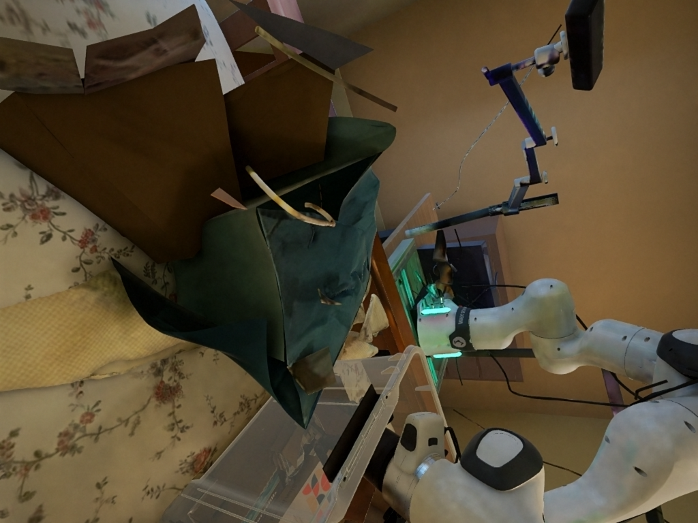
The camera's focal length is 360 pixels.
Q: How far does the camera sit from the point at (269, 95)? In centimeters, please.
A: 36.1 cm
Q: Is the teal bag at (307, 287) or is the point at (223, 404) the farther one from the camera?
A: The point at (223, 404)
Q: Under 20 cm from the camera, the point at (218, 404)? True or false?
A: False
Q: Compare the depth of the point at (563, 371) and the point at (227, 97). Which is farther?
A: The point at (563, 371)
